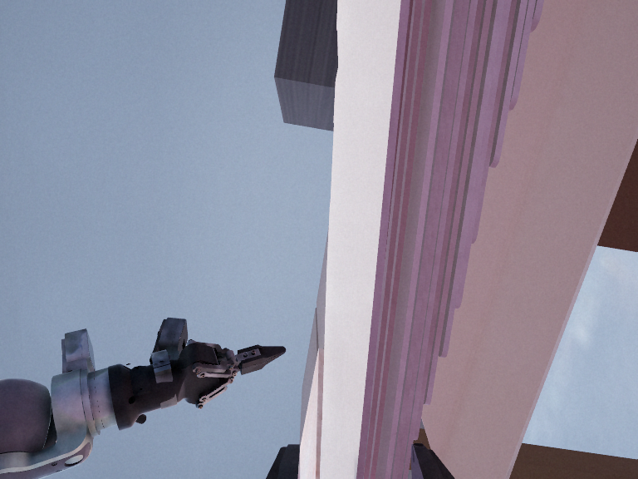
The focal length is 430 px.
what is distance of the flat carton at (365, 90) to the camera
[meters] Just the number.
0.109
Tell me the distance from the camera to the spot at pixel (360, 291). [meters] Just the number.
0.091
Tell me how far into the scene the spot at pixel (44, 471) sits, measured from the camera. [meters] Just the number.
0.408
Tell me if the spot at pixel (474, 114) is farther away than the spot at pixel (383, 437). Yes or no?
No.
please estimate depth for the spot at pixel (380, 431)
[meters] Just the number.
0.107
